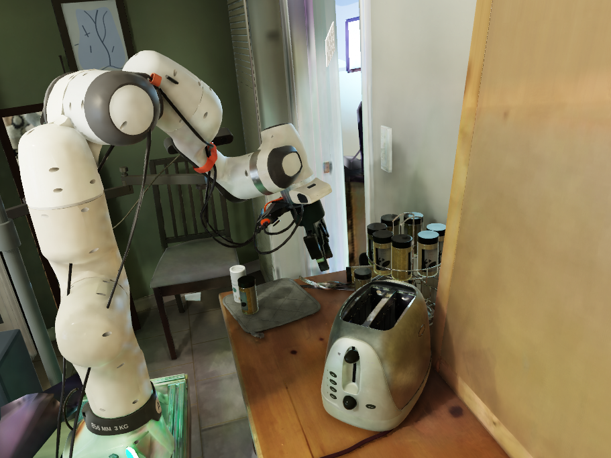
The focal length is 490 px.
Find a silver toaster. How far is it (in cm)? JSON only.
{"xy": [380, 336], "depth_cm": 80.9}
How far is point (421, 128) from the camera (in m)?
1.14
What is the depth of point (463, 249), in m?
0.85
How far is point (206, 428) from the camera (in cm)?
210.1
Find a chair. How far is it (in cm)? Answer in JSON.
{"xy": [196, 261], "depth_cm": 249.4}
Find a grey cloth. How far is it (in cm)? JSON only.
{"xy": [282, 306], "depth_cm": 125.7}
